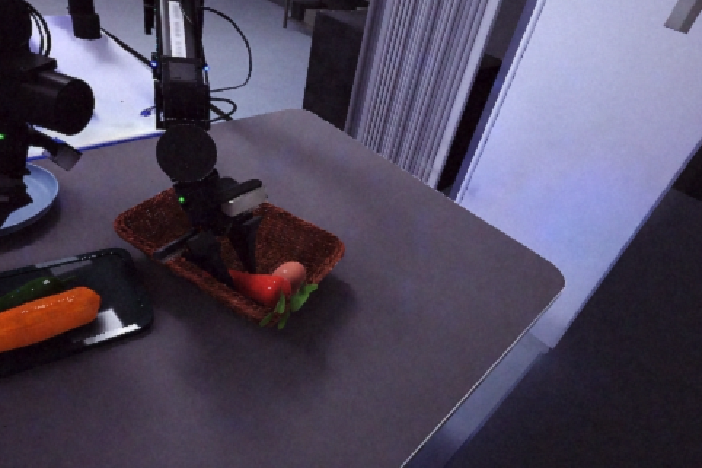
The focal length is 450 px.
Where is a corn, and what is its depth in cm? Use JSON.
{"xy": [21, 327], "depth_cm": 49.0}
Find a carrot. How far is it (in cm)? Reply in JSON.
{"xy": [278, 285], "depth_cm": 56.2}
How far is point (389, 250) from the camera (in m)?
0.80
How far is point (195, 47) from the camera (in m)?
0.58
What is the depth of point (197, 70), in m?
0.55
